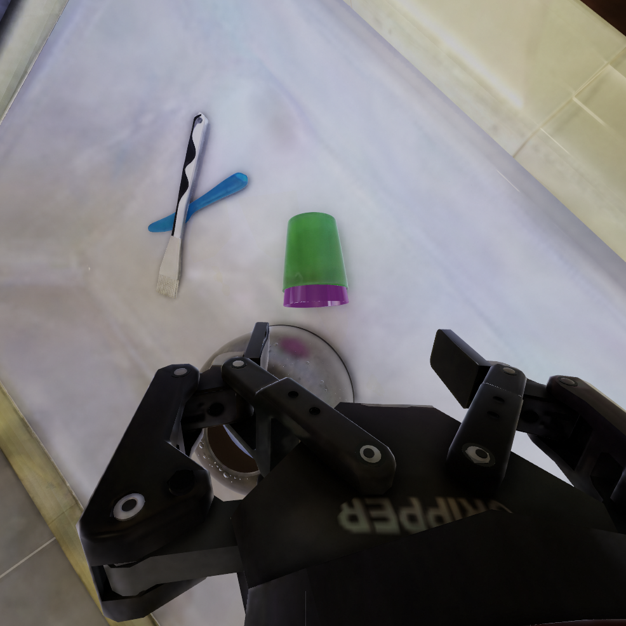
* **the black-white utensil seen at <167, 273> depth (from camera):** 0.439 meters
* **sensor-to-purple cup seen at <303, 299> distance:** 0.325 meters
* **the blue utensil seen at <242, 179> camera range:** 0.405 meters
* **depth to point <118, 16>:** 0.297 meters
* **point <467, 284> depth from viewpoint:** 0.343 meters
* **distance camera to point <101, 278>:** 0.476 meters
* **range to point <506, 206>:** 0.206 meters
